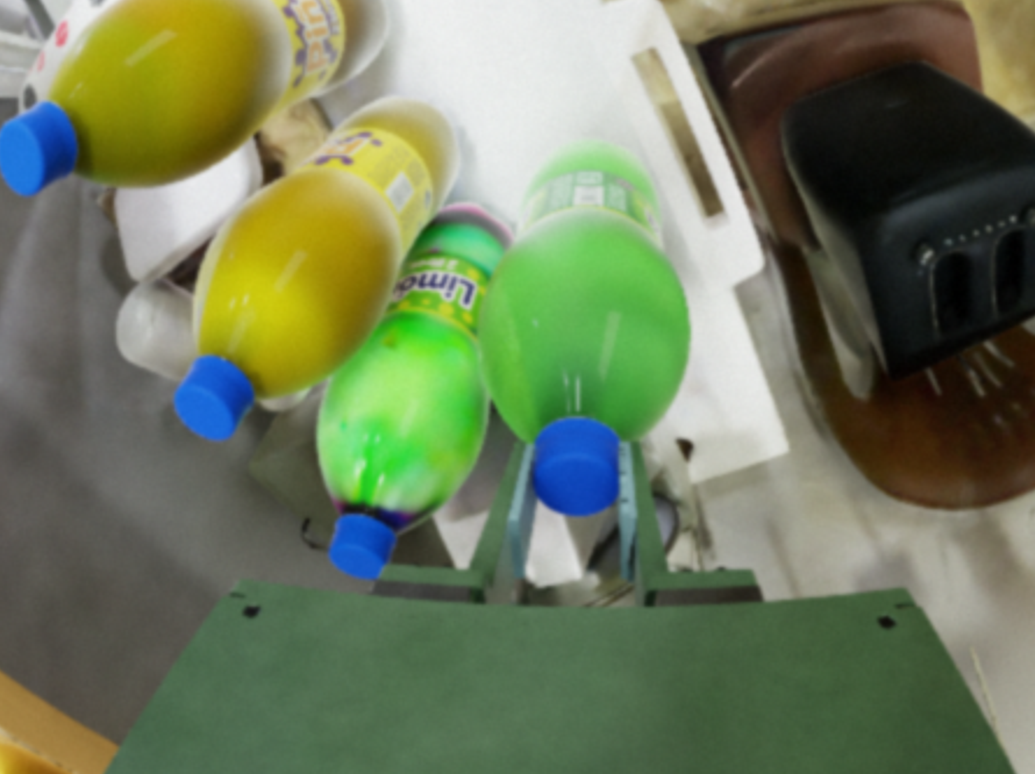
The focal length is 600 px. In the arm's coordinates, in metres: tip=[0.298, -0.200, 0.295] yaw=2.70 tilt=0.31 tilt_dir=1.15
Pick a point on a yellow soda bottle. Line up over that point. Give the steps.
Yellow soda bottle: at (296, 22)
Going straight down, the gripper lands at: (589, 164)
Offset right in the picture ~ -0.149 m
Offset up in the picture ~ 0.145 m
Picture right, in the arm's axes = (cos(yaw), sin(yaw)) = (cos(2.70), sin(2.70)) = (-0.904, 0.427)
Picture up, in the arm's axes = (-sin(yaw), cos(yaw)) = (-0.427, -0.904)
Move = offset right * picture right + offset up * picture up = -0.149 * (-0.904, 0.427) + 0.145 * (-0.427, -0.904) = (0.073, -0.195) m
Target = tip + move = (0.298, -0.200) + (0.073, -0.195) = (0.371, -0.395) m
Length of the move = sqrt(0.073**2 + (-0.195)**2) = 0.208 m
Already lined up (within 0.02 m)? 0.208 >= 0.02, so no
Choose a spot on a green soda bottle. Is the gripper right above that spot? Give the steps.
Green soda bottle: at (570, 312)
Going straight down, the gripper lands at: (589, 164)
Offset right in the picture ~ -0.003 m
Offset up in the picture ~ 0.039 m, ignoring height (the point only appears below the landing spot because of the viewpoint)
Picture right, in the arm's axes = (cos(yaw), sin(yaw)) = (cos(2.70), sin(2.70)) = (-0.904, 0.427)
Picture up, in the arm's axes = (-sin(yaw), cos(yaw)) = (-0.427, -0.904)
Move = offset right * picture right + offset up * picture up = -0.003 * (-0.904, 0.427) + 0.039 * (-0.427, -0.904) = (-0.014, -0.037) m
Target = tip + move = (0.298, -0.200) + (-0.014, -0.037) = (0.284, -0.237) m
Length of the move = sqrt((-0.014)**2 + (-0.037)**2) = 0.040 m
Lined up (within 0.02 m)? 0.040 >= 0.02, so no
